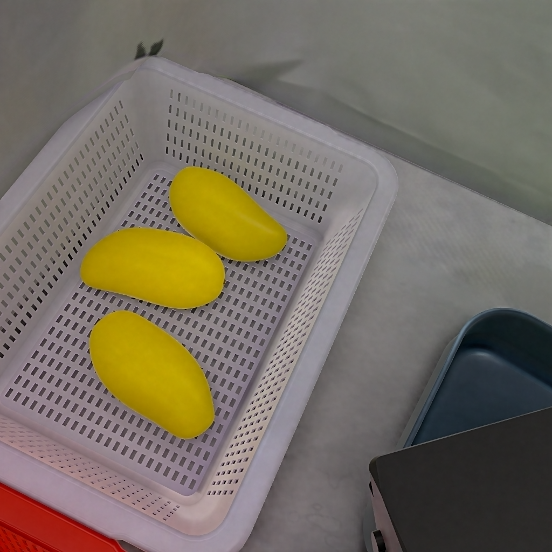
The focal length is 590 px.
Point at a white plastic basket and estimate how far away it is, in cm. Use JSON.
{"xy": [140, 94], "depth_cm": 52.7}
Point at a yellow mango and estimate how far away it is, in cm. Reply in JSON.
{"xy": [132, 363], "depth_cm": 44.8}
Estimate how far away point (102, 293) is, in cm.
52.6
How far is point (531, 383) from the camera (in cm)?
54.0
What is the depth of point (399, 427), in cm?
51.2
